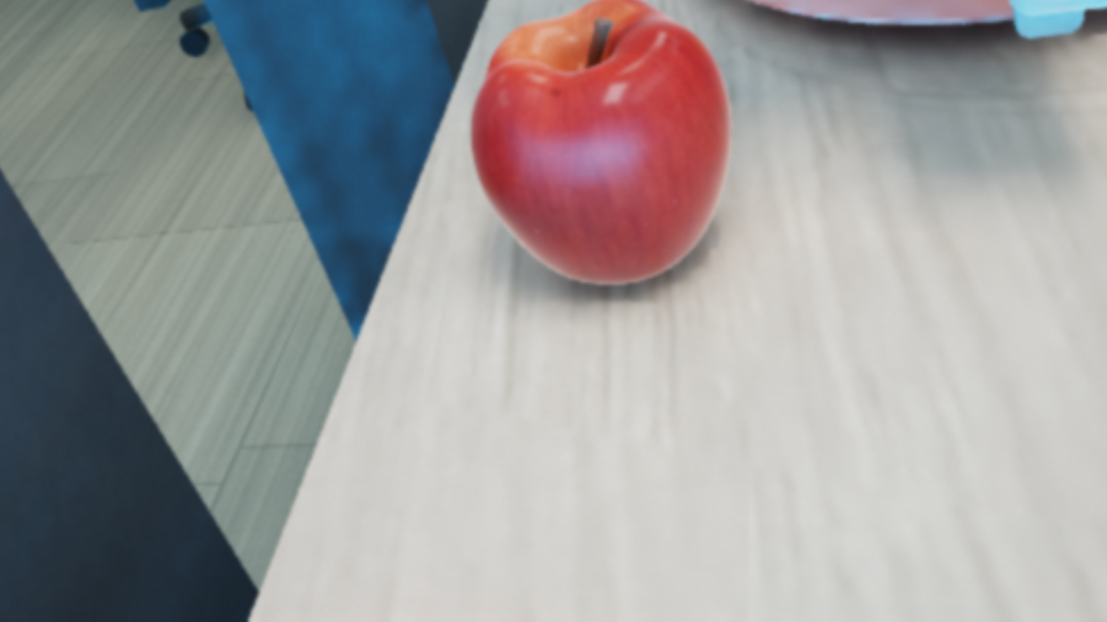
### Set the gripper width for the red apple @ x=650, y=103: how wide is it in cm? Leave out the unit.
7.1

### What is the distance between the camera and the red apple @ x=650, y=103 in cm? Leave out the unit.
30.1

